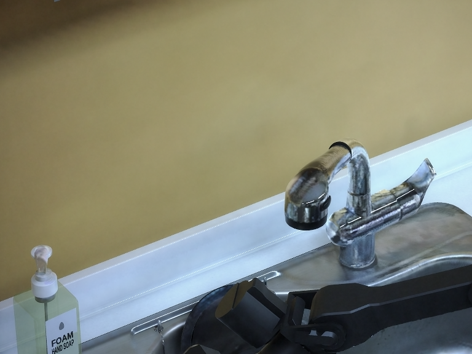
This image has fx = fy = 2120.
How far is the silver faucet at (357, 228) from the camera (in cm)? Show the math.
Real span ≈ 11.5 cm
Endpoints: (339, 259), (382, 189)
Span in the image = √((382 − 339)² + (259 − 189)²) = 82 px
Depth = focal length × real span ÷ span in the image = 2120 × 11.5 ÷ 82 = 297.3 cm
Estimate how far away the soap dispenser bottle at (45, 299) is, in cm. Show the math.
Real span ≈ 8.0 cm
Endpoints: (13, 302), (76, 298)
Span in the image = √((76 − 13)² + (302 − 298)²) = 63 px
Depth = focal length × real span ÷ span in the image = 2120 × 8.0 ÷ 63 = 269.2 cm
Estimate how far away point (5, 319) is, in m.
2.786
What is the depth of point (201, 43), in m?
2.798
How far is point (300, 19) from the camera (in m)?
2.881
